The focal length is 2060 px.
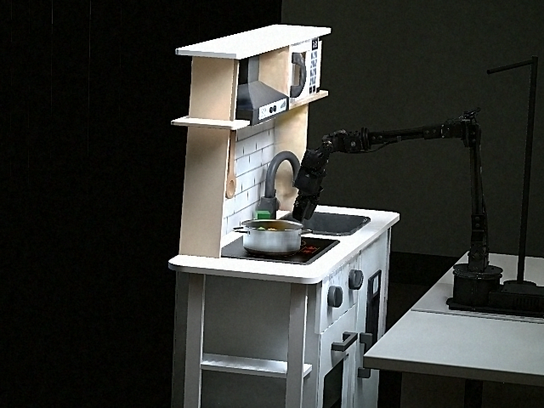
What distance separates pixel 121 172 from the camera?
18.352 feet

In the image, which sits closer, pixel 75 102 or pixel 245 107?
pixel 245 107

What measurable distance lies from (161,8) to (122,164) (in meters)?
0.434

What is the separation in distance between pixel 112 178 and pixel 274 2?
2.412 ft

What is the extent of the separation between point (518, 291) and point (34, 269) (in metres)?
1.541

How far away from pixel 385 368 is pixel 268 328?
0.306 m

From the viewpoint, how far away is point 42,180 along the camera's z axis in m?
5.170

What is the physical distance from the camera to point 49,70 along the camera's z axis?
5.140 metres

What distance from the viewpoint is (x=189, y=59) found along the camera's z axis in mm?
5692

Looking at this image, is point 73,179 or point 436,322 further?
point 73,179

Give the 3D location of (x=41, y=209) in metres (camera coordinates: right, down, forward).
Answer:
(-0.579, 0.014, 5.181)

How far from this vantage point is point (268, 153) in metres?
4.457

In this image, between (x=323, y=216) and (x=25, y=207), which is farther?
(x=25, y=207)

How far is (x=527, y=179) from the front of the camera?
14.239 feet

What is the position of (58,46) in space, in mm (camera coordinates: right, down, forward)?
(-544, -402, 5257)

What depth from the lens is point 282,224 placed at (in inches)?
159.91

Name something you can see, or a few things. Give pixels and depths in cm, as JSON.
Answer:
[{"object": "tap spout", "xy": [283, 155], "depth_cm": 439.6}, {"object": "silver pot", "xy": [287, 243], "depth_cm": 396.6}, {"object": "oven knob", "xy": [354, 274], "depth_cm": 411.2}]

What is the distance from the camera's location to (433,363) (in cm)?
369.6
